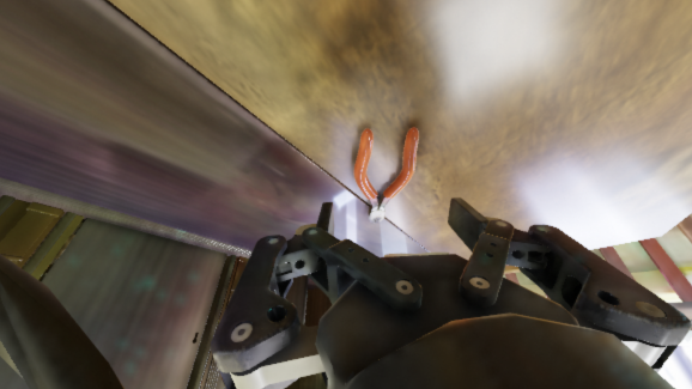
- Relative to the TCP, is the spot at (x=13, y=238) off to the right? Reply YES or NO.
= NO
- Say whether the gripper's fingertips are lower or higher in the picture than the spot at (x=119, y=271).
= higher
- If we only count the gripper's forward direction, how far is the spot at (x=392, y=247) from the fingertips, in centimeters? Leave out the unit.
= 13
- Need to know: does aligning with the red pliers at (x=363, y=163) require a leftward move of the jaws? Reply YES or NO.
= YES
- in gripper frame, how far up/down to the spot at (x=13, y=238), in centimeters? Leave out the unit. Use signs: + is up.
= -3
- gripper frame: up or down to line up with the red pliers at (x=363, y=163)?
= up
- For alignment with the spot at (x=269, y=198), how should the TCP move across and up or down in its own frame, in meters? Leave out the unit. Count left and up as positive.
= 0.11, -0.01
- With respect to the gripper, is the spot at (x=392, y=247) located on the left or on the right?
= right
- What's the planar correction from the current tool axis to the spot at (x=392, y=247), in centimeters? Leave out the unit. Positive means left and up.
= -3, -13
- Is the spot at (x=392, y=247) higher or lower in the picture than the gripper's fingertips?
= lower
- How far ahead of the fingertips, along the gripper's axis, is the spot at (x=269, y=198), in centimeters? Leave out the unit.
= 5
